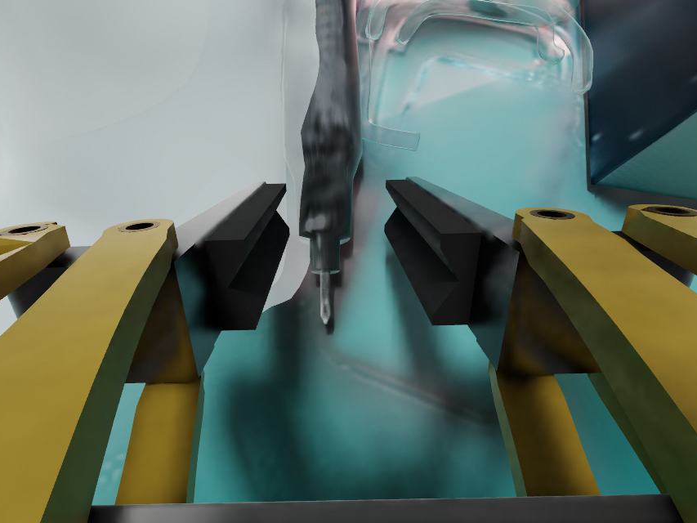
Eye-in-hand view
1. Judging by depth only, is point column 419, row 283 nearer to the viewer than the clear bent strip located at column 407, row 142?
yes
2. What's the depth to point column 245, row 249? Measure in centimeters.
6.4
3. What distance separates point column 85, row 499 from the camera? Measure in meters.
0.016
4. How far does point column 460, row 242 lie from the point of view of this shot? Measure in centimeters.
6.5
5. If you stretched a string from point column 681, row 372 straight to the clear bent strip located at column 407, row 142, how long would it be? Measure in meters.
0.139
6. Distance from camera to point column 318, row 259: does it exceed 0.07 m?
yes
